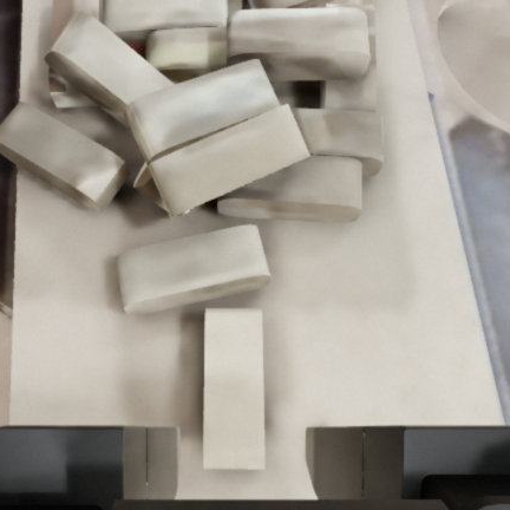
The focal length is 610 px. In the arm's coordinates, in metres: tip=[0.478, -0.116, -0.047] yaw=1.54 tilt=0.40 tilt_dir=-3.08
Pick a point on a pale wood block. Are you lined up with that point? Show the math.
Pale wood block: pixel (246, 404)
Spot straight below the gripper: (241, 444)
Gap right in the image ~ 0.003 m
Gap up in the image ~ 0.014 m
Image right, in the arm's axes = (cos(yaw), sin(yaw)) = (cos(1.54), sin(1.54)) = (0.031, 1.000)
Image up, in the arm's axes = (-sin(yaw), cos(yaw)) = (-1.000, 0.031)
Move = gap right * image right + gap up * image up = 0.003 * (0.031, 1.000) + 0.014 * (-1.000, 0.031) = (-0.014, 0.003) m
Goal = tip + move = (0.478, -0.116) + (-0.014, 0.003) = (0.464, -0.113) m
Length of the move = sqrt((-0.014)**2 + 0.003**2) = 0.014 m
Lined up (within 0.02 m)? 0.014 < 0.02, so yes
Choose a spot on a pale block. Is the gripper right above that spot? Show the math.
Pale block: pixel (327, 46)
Spot straight below the gripper: (241, 444)
Gap right in the image ~ 0.039 m
Gap up in the image ~ 0.161 m
Image right, in the arm's axes = (cos(yaw), sin(yaw)) = (cos(1.54), sin(1.54)) = (0.031, 1.000)
Image up, in the arm's axes = (-sin(yaw), cos(yaw)) = (-1.000, 0.031)
Move = gap right * image right + gap up * image up = 0.039 * (0.031, 1.000) + 0.161 * (-1.000, 0.031) = (-0.160, 0.044) m
Goal = tip + move = (0.478, -0.116) + (-0.160, 0.044) = (0.318, -0.072) m
Length of the move = sqrt((-0.160)**2 + 0.044**2) = 0.166 m
Lined up (within 0.02 m)? 0.166 >= 0.02, so no
